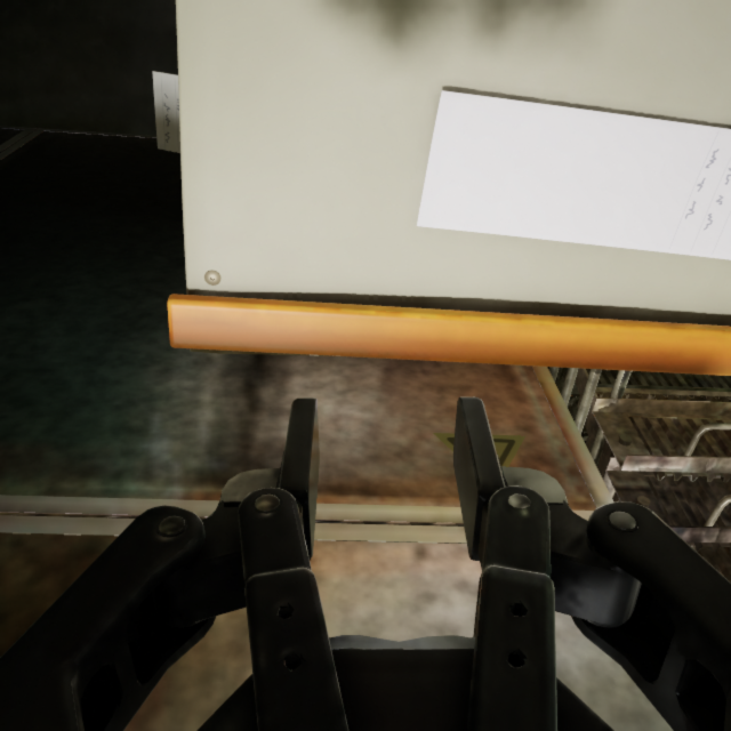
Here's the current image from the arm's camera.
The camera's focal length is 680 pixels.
Is it the spot at 5,174 or the white paper sheet located at 533,197 that's closer to the camera?
The white paper sheet located at 533,197.
Tell me which of the spot at 120,57 and the spot at 695,268 sits nearer to the lens.
The spot at 695,268.
What is the Euclidean distance between the orange side rail located at 207,323 and the white paper sheet located at 533,197, in cm?
~19.1 cm.
So how far away from us is the spot at 329,627 in this picture, in cm?
~31.5 cm.
Find the distance between the orange side rail located at 207,323 and the camera. Give it in cm.
~37.9 cm.
Depth-wise, which is further back, the spot at 218,605 or the spot at 713,222?
The spot at 713,222.
Work out how far the spot at 63,141 is from the camera's viewpoint. Give it in cm.
~95.4 cm.
